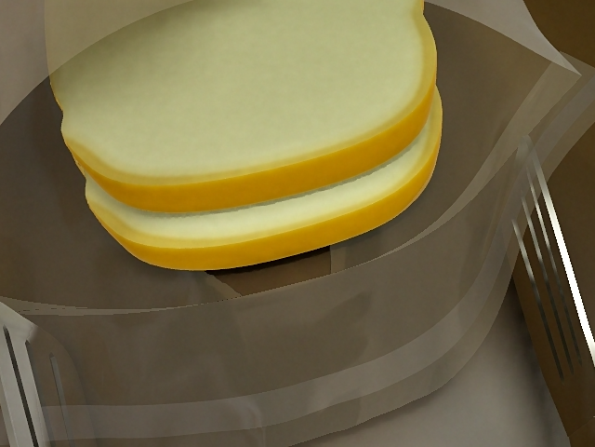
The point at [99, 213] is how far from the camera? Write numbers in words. one hundred sixty-four millimetres
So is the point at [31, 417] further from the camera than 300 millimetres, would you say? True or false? false
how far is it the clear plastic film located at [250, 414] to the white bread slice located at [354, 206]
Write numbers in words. fifty-five millimetres
